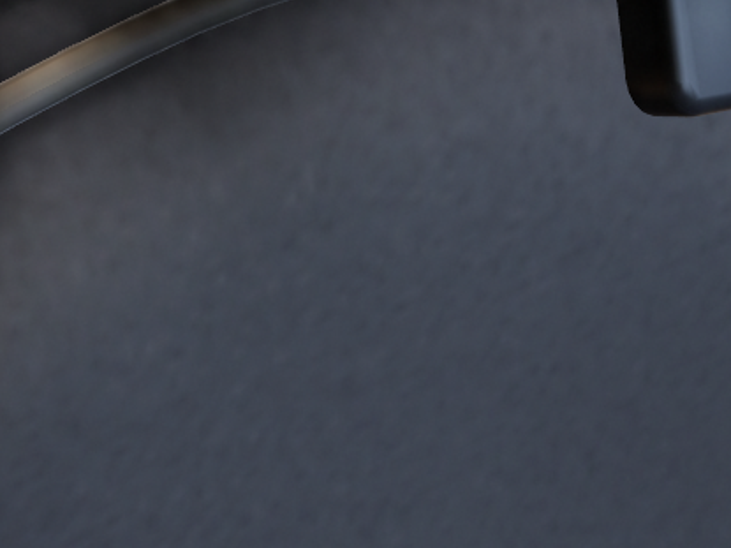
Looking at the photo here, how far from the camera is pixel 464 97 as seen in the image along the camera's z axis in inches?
21.03

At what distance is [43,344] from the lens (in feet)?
1.69

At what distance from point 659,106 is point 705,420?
10.9 cm

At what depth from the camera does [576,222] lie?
54.9 cm

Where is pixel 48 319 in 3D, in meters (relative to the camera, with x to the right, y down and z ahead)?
(-0.032, 0.005, 0.514)

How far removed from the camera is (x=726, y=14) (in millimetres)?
474

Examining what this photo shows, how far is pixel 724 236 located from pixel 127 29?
0.266 ft

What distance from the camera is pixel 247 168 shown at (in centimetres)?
52.1

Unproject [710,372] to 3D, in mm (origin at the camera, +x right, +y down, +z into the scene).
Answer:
(39, 11, 573)

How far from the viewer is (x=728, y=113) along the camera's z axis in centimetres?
55.7

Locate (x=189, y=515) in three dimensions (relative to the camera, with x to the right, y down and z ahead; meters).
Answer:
(-0.019, 0.025, 0.538)

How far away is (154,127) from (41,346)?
0.03 meters

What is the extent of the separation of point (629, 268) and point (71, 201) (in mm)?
73

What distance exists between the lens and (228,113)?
0.52 meters

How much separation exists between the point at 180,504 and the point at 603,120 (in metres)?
0.06

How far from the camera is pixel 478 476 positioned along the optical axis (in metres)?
0.56

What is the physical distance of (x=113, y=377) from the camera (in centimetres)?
52.0
